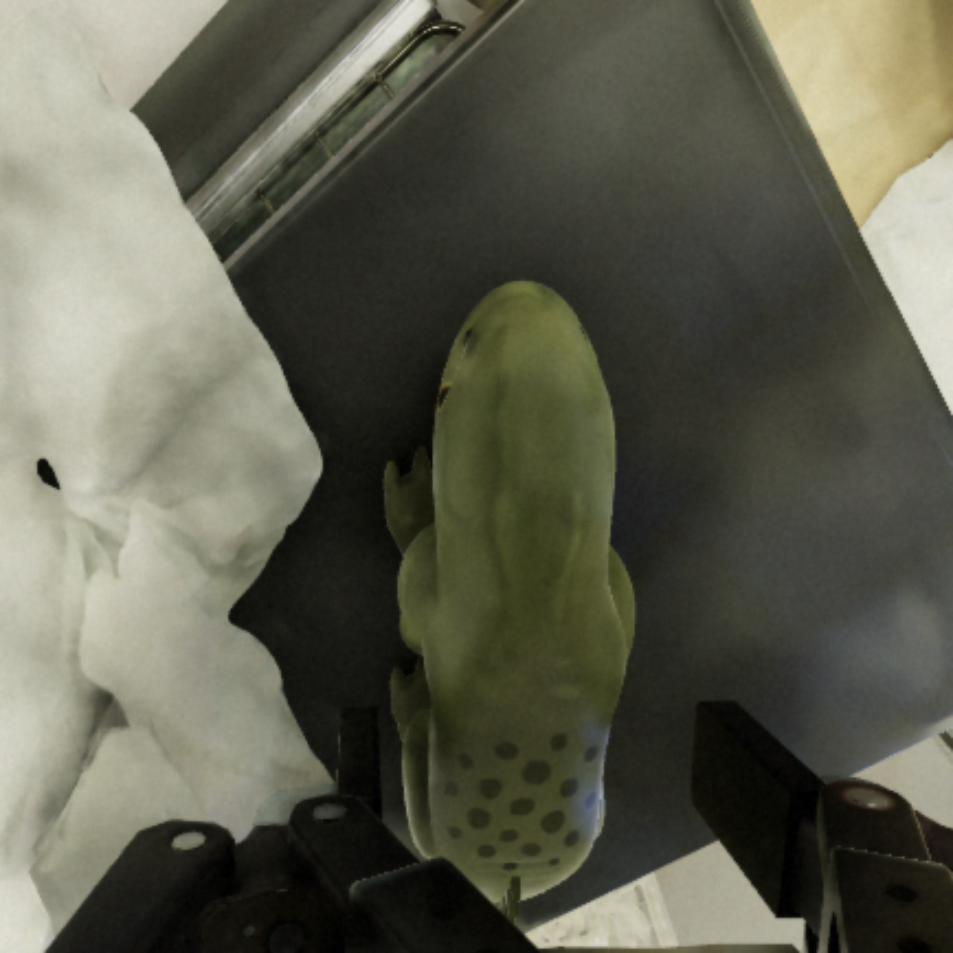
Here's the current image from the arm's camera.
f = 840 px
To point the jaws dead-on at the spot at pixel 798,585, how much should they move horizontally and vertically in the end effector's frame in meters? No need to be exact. Just 0.07 meters to the right and 0.02 meters up.
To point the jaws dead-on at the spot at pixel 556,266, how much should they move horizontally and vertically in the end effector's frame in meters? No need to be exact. Just 0.00 meters to the right and 0.09 meters up.
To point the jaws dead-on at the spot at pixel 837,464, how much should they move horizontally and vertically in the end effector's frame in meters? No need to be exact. Just 0.07 meters to the right and 0.05 meters up.
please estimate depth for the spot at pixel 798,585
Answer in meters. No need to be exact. The spot at pixel 798,585 sits about 0.20 meters away.
